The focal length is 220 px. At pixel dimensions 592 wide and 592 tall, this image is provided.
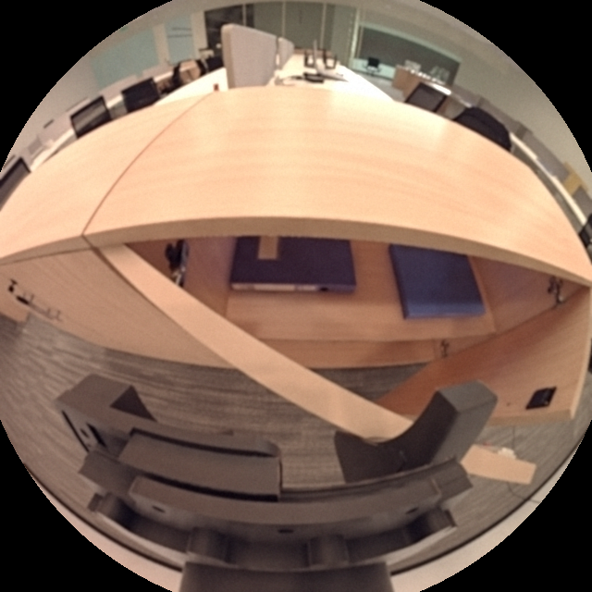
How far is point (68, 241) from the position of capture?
0.122 meters

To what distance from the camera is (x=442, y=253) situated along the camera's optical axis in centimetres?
59.7

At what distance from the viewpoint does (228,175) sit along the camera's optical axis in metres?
0.144

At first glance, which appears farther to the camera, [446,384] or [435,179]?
[446,384]

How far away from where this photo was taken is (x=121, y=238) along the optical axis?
132mm

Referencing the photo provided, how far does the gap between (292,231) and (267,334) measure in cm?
40.2

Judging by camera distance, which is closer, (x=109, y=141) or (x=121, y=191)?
(x=121, y=191)

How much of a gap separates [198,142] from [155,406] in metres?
1.088

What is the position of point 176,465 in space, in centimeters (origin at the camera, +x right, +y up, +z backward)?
(-2.0, -2.8, -2.5)

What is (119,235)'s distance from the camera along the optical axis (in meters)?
0.129

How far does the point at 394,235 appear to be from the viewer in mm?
135

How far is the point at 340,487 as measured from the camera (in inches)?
1.13

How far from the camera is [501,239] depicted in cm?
13.5

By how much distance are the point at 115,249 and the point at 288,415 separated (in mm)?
898

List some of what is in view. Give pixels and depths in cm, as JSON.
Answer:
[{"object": "cabinet door", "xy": [284, 380], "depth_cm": 10.5}]

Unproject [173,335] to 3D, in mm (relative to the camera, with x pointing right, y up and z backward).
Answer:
(-246, -79, -392)

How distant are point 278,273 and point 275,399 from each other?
1.959 feet

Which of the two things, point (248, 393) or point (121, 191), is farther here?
point (248, 393)
